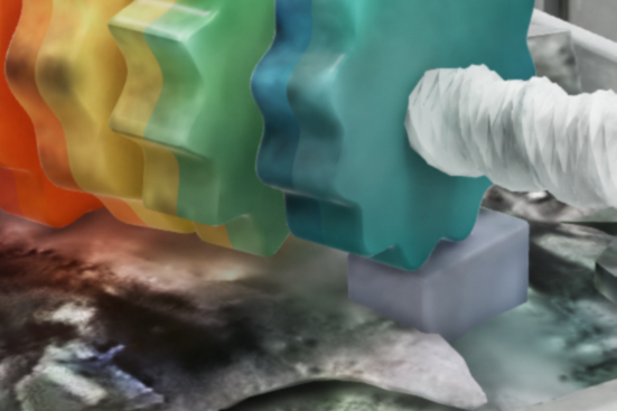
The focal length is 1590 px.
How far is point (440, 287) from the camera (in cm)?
45.0
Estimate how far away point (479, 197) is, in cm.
46.3
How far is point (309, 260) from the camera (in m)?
0.493
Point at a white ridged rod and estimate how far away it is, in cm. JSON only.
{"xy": [469, 123], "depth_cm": 41.1}
